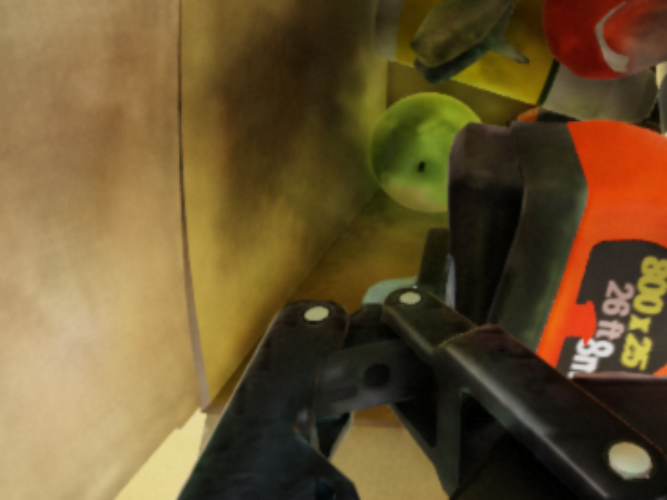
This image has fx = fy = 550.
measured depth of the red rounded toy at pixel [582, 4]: 21.0cm
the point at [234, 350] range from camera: 23.3cm
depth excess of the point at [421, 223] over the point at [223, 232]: 12.6cm
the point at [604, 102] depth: 26.7cm
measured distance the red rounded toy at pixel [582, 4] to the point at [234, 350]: 20.1cm
